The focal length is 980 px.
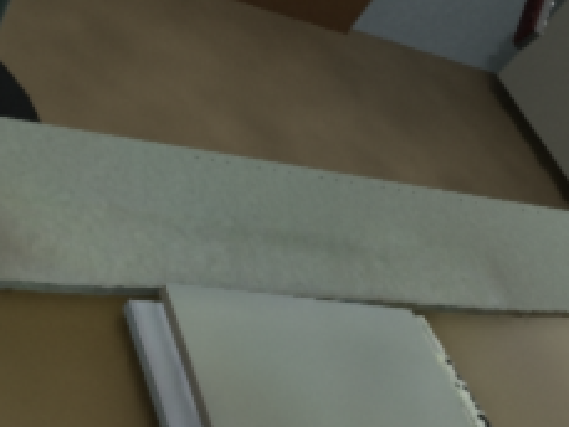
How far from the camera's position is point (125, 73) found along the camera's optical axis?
6.346 ft

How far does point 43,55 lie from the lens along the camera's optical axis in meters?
1.819

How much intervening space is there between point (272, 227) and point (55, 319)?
139 millimetres

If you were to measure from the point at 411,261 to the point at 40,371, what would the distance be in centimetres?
23.5

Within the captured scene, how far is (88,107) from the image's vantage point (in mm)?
1786

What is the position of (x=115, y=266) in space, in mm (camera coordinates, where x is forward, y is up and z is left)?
(388, -21, 67)

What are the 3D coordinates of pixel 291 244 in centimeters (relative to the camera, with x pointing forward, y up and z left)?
(46.7, -1.5, -0.3)

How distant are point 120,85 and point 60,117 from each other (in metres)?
0.207

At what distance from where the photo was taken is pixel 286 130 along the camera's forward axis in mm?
2133

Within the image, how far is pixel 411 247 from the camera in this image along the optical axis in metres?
0.527

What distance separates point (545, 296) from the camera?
1.873 ft

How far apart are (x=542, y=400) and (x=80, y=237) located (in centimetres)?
25.6

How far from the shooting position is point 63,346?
13.85 inches

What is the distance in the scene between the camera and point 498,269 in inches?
22.14

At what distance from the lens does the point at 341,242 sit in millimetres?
493

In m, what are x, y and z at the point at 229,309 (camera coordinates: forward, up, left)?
(0.396, -0.039, 0.022)
